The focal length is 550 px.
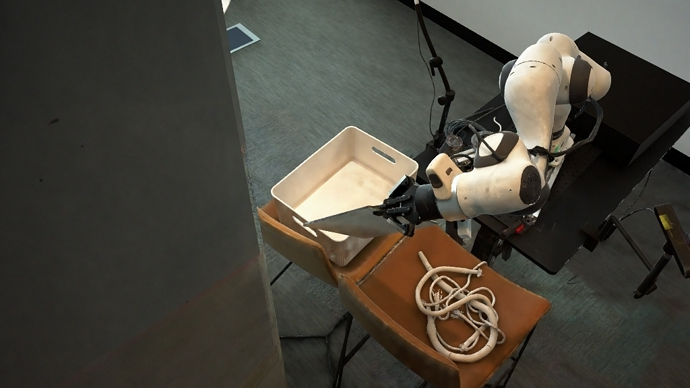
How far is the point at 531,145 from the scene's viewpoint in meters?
1.160

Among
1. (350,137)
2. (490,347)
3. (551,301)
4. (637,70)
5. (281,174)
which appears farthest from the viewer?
(281,174)

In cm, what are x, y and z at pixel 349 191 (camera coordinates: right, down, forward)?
(1.5, -0.8, 181.3)

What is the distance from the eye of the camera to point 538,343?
226.3 cm

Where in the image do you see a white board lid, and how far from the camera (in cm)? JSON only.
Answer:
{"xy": [369, 223], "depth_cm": 131.5}

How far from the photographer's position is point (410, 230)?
3.664 feet

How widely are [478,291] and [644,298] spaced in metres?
1.233

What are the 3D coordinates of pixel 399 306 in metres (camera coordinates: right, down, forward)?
(0.157, 0.323, 1.568)

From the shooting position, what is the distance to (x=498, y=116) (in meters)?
2.056

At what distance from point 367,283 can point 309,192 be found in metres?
0.388

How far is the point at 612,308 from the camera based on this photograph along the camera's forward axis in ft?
7.780

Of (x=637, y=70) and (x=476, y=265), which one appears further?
(x=637, y=70)

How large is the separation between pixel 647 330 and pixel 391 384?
1.119 metres

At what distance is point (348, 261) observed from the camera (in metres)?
1.629

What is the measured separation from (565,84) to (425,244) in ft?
2.088

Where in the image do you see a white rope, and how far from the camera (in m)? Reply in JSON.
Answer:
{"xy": [432, 327], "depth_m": 1.514}

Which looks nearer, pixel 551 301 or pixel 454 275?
pixel 454 275

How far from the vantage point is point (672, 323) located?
7.638ft

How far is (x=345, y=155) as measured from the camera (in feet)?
6.139
